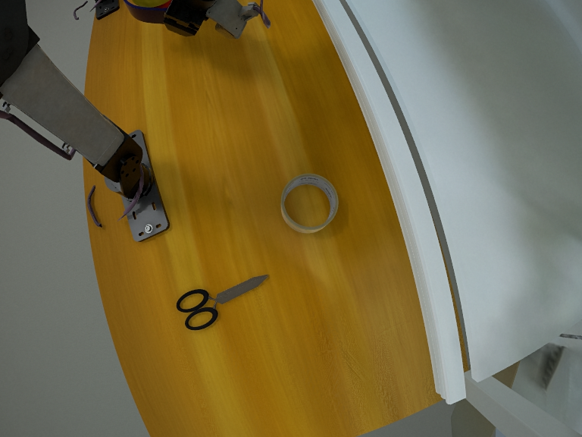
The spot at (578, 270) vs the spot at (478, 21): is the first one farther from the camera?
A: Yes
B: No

B: No

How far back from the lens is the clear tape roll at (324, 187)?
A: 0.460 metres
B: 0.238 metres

A: 0.460 metres

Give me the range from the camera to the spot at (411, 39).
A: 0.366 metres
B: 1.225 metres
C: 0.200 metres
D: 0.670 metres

A: 0.366 metres

